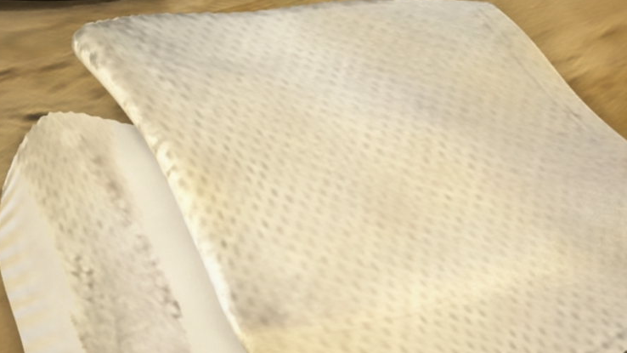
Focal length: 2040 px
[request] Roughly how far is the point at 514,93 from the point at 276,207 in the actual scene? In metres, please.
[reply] In the real scene, the point at 514,93 and the point at 276,207 are separated by 0.090 metres, point to point.
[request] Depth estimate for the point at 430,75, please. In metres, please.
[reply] The point at 430,75 has a depth from the camera of 0.603 metres.
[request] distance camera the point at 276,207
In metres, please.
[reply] The point at 276,207 sits 0.556 metres from the camera.
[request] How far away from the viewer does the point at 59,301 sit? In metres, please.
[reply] The point at 59,301 is at a depth of 0.563 metres.
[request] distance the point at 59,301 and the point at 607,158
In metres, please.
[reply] Measured in 3D, the distance from the point at 59,301 to the point at 607,158 is 0.161 metres.
